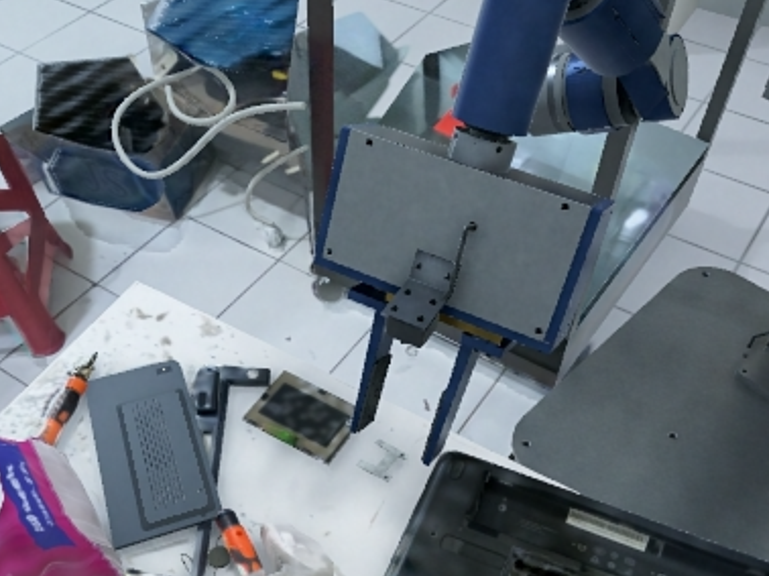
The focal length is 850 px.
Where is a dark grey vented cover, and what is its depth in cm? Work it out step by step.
Position in the image: (163, 483)
Edges: (99, 465), (203, 439)
Apparent span = √((203 - 99)² + (465 - 439)²) = 107 px
Actual span ≈ 7.7 cm
Distance = focal length · actual span / apparent span = 850 · 7.7 / 107 = 61.2 cm
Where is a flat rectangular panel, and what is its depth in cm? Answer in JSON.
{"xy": [300, 399], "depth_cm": 66.2}
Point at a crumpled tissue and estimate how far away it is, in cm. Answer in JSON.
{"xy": [312, 572], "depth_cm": 53.0}
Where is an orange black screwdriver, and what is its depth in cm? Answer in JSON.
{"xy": [66, 412], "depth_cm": 64.3}
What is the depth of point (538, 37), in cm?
42.9
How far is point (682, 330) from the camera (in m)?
1.311
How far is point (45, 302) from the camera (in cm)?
181.5
